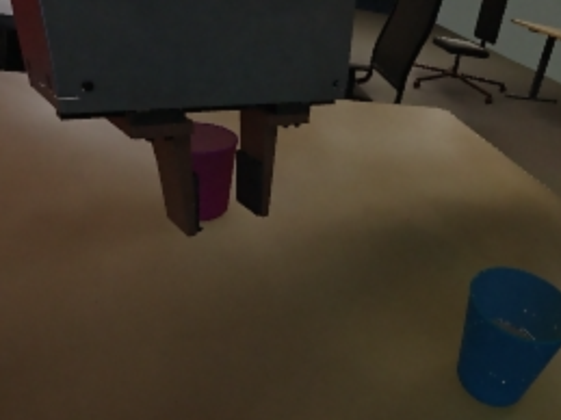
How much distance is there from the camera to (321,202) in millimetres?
520

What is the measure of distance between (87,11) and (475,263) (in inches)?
14.98

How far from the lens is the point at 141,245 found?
44.3cm

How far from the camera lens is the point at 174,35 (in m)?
0.209

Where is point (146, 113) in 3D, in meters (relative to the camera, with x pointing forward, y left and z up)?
(0.220, 0.050, 0.042)

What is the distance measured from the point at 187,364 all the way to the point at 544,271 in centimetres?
35.6

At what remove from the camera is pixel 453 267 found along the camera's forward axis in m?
0.412

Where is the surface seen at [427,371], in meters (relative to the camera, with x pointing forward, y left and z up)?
(0.304, -0.116, -0.124)

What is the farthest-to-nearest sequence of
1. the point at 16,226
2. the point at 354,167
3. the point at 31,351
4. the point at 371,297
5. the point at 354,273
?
the point at 354,167
the point at 16,226
the point at 354,273
the point at 371,297
the point at 31,351

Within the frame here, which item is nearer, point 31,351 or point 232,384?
point 232,384

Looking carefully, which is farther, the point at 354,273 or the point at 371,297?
the point at 354,273

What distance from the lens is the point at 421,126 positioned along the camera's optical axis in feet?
2.568

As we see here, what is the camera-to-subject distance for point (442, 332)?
0.337 metres

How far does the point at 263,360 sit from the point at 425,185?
35.8 cm

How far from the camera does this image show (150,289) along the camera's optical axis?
39.3cm

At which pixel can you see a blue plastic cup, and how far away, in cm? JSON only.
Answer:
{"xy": [512, 325], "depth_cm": 29.5}

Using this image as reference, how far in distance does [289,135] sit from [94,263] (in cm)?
35.6

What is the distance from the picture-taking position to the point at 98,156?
1.944ft
